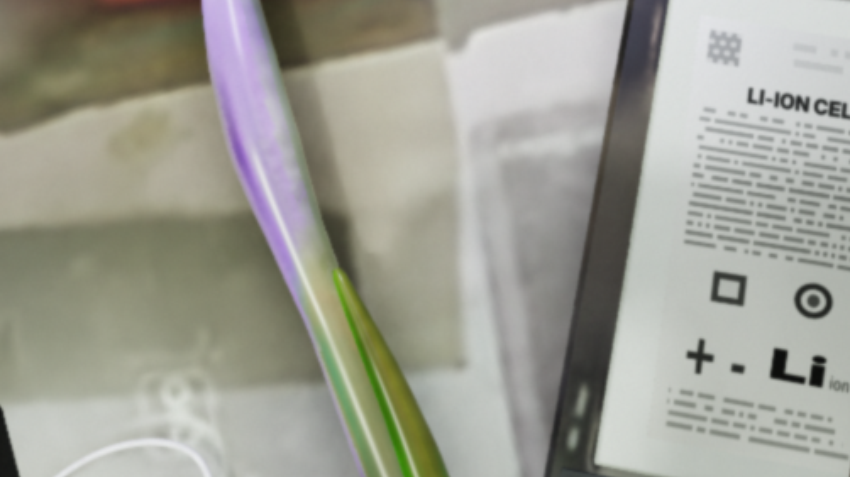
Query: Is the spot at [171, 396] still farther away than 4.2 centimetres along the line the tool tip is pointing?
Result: Yes.
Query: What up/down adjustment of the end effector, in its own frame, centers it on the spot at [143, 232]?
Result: Down 1.9 centimetres.
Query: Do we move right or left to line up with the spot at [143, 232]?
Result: Left.
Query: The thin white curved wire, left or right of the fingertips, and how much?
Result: Left 6.8 centimetres.
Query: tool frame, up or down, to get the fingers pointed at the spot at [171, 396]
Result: Down.
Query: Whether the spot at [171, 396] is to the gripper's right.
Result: No.
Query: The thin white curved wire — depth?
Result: Approx. 17.3 centimetres.
